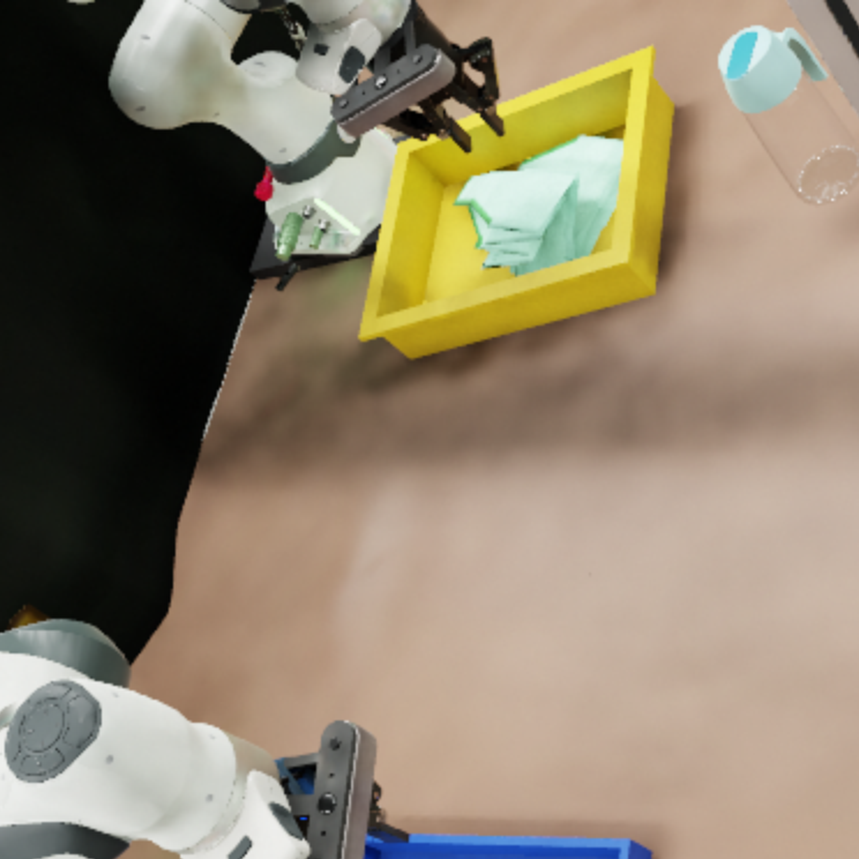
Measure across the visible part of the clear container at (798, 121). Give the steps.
Actual size ≈ 6.9 cm
Edges: (762, 145), (828, 103)
Apparent size = √((828 − 762)² + (145 − 103)²) = 78 px
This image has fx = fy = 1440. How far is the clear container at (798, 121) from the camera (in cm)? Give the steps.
Distance = focal length × actual size ÷ apparent size = 1440 × 6.9 ÷ 78 = 127.4 cm
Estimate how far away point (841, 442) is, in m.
1.291
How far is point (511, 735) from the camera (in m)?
1.374
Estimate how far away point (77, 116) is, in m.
1.772
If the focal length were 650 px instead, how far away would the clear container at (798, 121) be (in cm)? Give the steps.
Distance = focal length × actual size ÷ apparent size = 650 × 6.9 ÷ 78 = 57.5 cm
